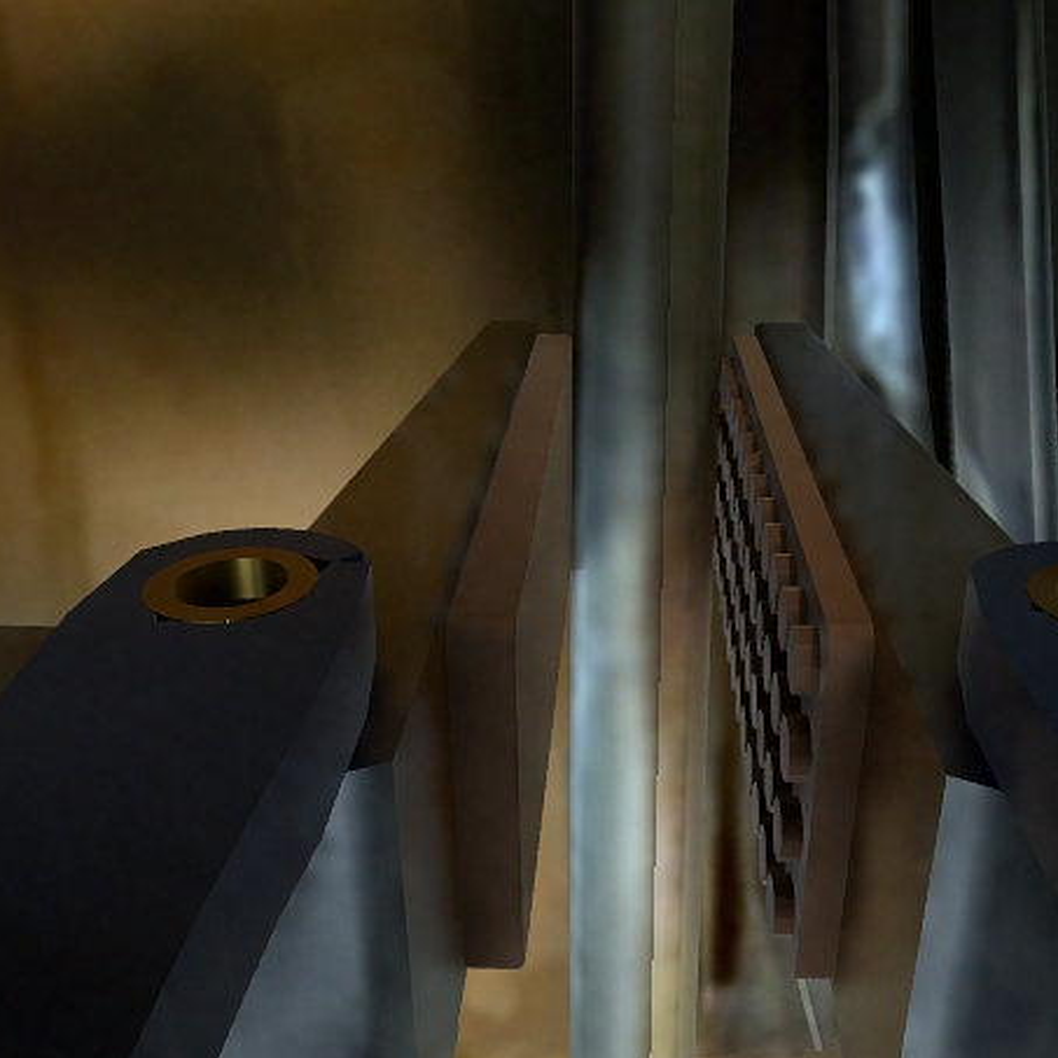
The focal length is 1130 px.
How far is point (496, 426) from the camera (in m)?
0.071
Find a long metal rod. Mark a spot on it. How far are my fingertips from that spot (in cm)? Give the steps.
Where the fingertips would meet: at (643, 453), depth ~ 9.9 cm
Long metal rod: at (650, 898), depth ~ 10.4 cm
Forward = object depth - fingertip depth = 10.4 - 9.9 = 0.5 cm
Right of the fingertips ~ 0.1 cm
Down from the fingertips ~ 4.0 cm
Straight-line distance = sqrt(forward**2 + right**2 + down**2) = sqrt(0.5**2 + 0.1**2 + 4.0**2) = 4.0 cm
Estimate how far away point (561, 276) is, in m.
0.135
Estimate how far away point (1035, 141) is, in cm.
11.0
